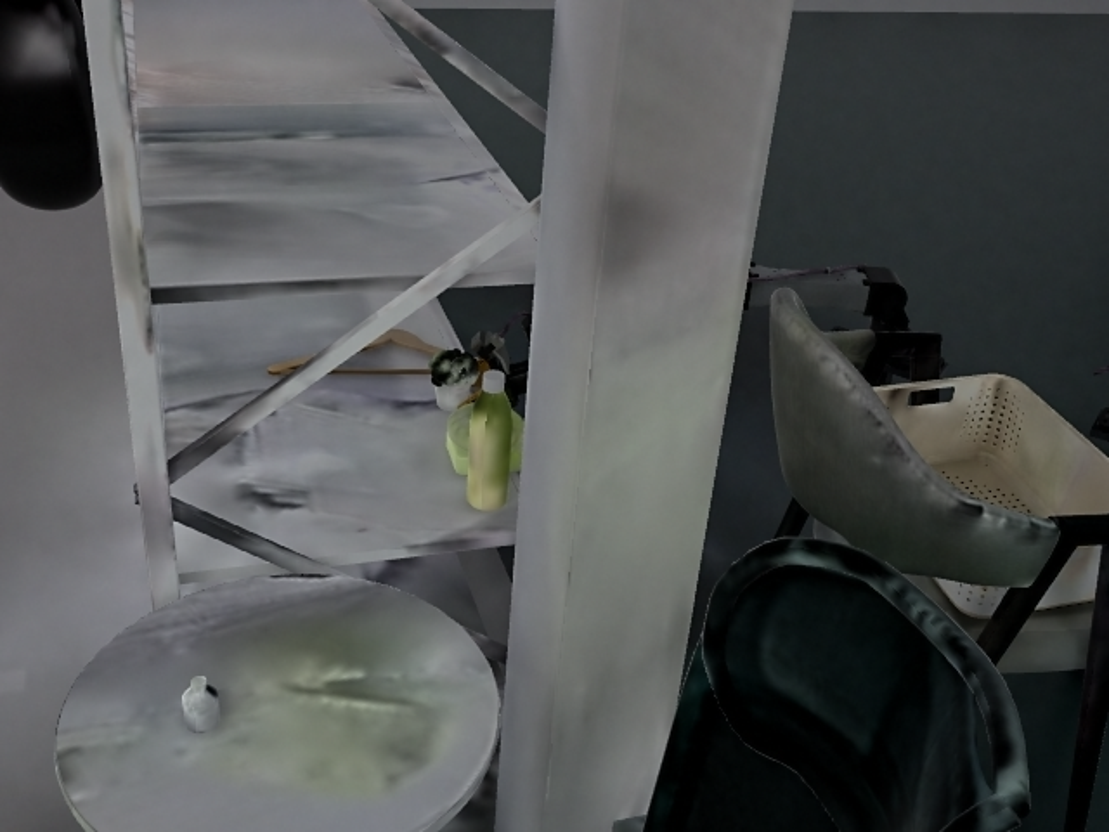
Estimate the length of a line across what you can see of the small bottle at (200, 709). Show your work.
Real span ~ 6.8 cm
Opposite edges: (197, 676), (203, 733)
Span in pixels = sqrt((203 - 197)**2 + (733 - 676)**2) = 57 px
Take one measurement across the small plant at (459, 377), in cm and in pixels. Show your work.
Real span ~ 8.3 cm
Opposite edges: (433, 383), (479, 373)
Span in pixels = sqrt((479 - 433)**2 + (383 - 373)**2) = 47 px
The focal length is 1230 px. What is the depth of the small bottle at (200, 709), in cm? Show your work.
Depth = focal length * real span / span in pixels = 1230 * 6.8 / 57 = 146.7 cm
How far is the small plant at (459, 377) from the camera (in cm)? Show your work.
Depth = focal length * real span / span in pixels = 1230 * 8.3 / 47 = 217.2 cm
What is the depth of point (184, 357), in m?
2.24
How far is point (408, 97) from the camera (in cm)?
229.0
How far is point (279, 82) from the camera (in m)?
2.32
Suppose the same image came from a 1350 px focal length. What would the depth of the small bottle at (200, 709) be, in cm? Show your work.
Depth = focal length * real span / span in pixels = 1350 * 6.8 / 57 = 161.1 cm
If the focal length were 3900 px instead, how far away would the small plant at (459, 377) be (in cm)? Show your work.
Depth = focal length * real span / span in pixels = 3900 * 8.3 / 47 = 688.7 cm
